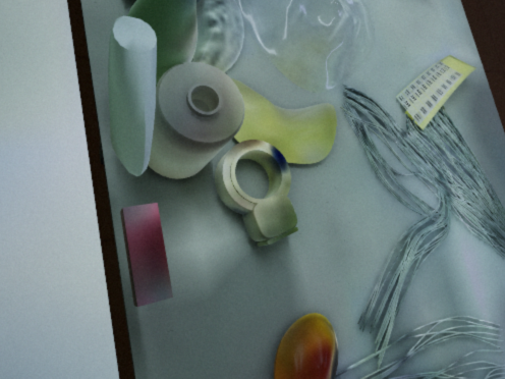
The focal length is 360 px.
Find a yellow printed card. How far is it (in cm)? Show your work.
Location: (446, 71)
Endpoints: (421, 74), (448, 97)
Apparent span = √((448 - 421)² + (97 - 74)²) = 35 px
Actual span ≈ 7.1 cm
Depth = focal length · actual span / apparent span = 360 · 7.1 / 35 = 73.0 cm
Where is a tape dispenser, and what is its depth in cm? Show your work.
Location: (268, 216)
Endpoints: (235, 144), (282, 238)
Apparent span = √((282 - 235)² + (238 - 144)²) = 105 px
Actual span ≈ 14.0 cm
Depth = focal length · actual span / apparent span = 360 · 14.0 / 105 = 48.0 cm
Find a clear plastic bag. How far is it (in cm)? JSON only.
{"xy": [338, 39], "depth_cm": 62.8}
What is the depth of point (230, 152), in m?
0.481
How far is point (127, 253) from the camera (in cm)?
30.9
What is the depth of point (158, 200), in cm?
46.3
